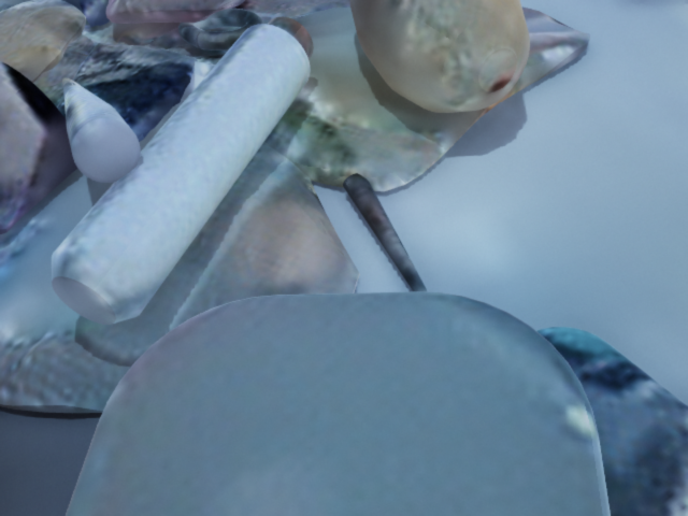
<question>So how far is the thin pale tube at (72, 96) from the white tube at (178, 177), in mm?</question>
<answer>53</answer>
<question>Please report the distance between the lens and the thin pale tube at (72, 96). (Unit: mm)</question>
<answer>200</answer>
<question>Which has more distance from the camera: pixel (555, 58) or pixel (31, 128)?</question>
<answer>pixel (555, 58)</answer>
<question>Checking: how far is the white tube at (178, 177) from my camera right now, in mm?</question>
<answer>170</answer>
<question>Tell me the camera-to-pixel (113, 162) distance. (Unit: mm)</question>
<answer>167</answer>
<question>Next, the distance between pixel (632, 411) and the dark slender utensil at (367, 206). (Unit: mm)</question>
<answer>88</answer>
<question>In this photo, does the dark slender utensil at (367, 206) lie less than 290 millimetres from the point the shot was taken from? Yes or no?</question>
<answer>Yes</answer>
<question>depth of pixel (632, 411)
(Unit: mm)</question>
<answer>126</answer>
